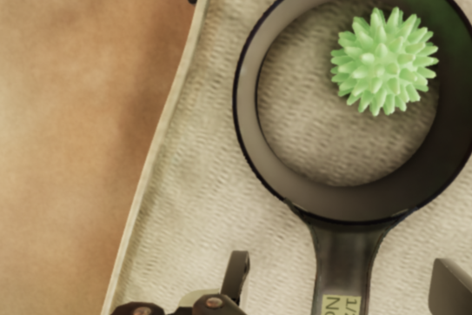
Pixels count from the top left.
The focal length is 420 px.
To be in line with the spot at pixel [169, 110], the fingertips should slide 7 centimetres left.
The lateral and vertical move bringing the gripper in line with the spot at pixel [198, 188] is 6 centimetres left and 2 centimetres up.
In the gripper's forward direction, the gap from the tips to the spot at pixel [198, 188] measures 3 centimetres.
The TCP, moving up or down in the tool frame to center on the spot at pixel [169, 110], needs to go 6 centimetres up.
Measured along the approach axis, the fingertips are short of the spot at pixel [169, 110] by 4 centimetres.
